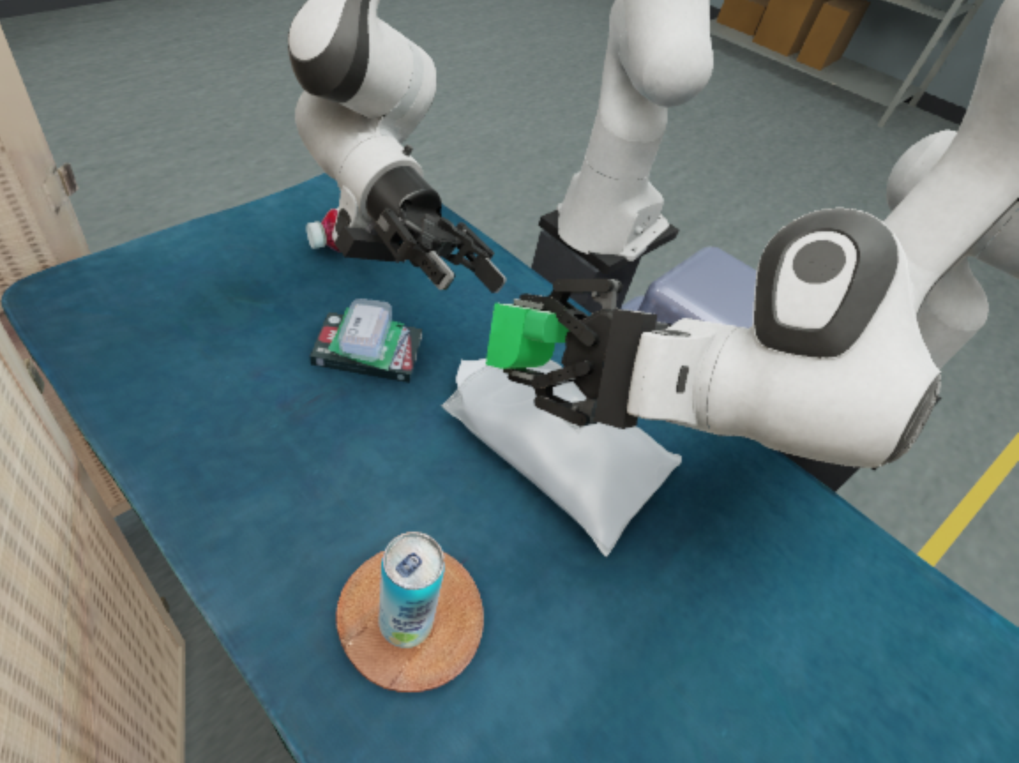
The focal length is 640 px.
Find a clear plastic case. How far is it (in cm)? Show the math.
Location: (361, 327)
Endpoints: (342, 323), (386, 334)
Span in pixels = √((386 - 342)² + (334 - 323)²) = 45 px
Physical span ≈ 6.4 cm
Distance from the camera = focal length × physical span / span in pixels = 640 × 6.4 / 45 = 91.0 cm
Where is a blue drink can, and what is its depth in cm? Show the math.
Location: (410, 581)
Endpoints: (379, 587), (439, 592)
Span in pixels = √((439 - 379)² + (592 - 587)²) = 60 px
Physical span ≈ 5.3 cm
Distance from the camera = focal length × physical span / span in pixels = 640 × 5.3 / 60 = 56.5 cm
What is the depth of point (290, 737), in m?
0.601
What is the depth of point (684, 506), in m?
0.819
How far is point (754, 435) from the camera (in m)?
0.482
